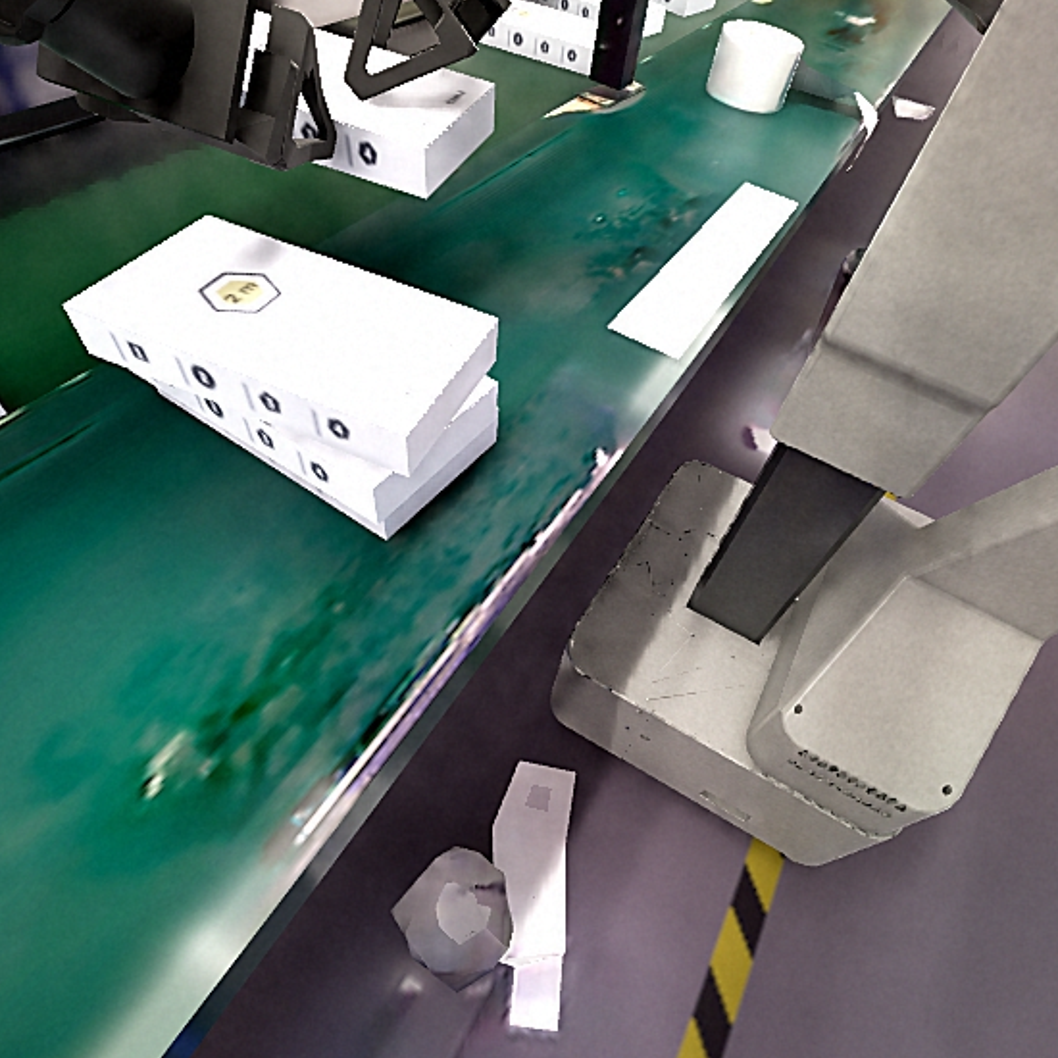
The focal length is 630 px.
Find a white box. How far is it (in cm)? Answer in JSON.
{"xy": [362, 347], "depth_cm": 32.7}
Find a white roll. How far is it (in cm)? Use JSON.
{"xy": [743, 70], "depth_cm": 80.3}
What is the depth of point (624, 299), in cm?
54.3
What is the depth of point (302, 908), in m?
0.881
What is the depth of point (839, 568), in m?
0.870
